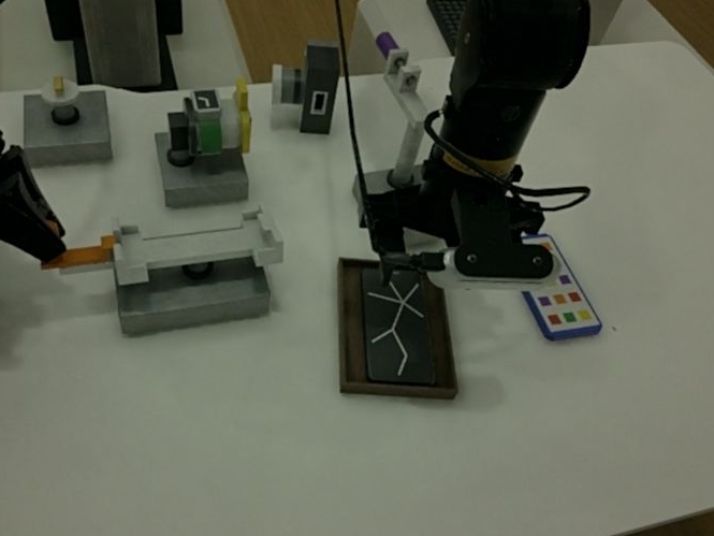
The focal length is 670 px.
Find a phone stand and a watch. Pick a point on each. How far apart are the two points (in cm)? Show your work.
Phone stand: at (158, 279), depth ≈ 57.7 cm
Watch: at (201, 97), depth ≈ 62.0 cm
Offset across the image ≈ 17.3 cm
Depth offset = 62.0 − 57.7 = 4.3 cm
Distance = √(offset across the image² + depth offset²) = √(17.3² + 4.3²) = 17.8 cm
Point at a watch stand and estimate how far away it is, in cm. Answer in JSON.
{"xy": [184, 160], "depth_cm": 65.9}
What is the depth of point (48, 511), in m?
0.48
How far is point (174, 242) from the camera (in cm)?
56.7
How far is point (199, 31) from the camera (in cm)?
140.1
